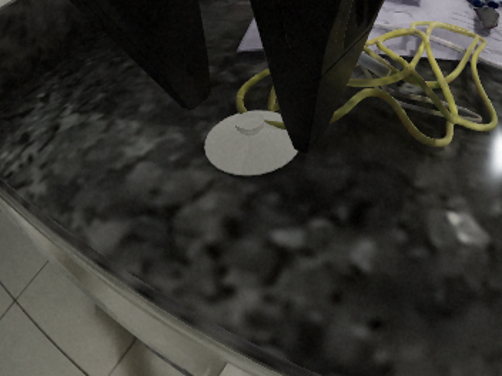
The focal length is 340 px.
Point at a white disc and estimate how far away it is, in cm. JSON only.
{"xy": [237, 144], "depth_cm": 10.6}
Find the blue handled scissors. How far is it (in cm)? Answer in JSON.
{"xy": [488, 20], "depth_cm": 14.2}
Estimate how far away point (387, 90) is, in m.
0.118
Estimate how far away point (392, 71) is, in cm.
11.2
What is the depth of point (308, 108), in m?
0.066
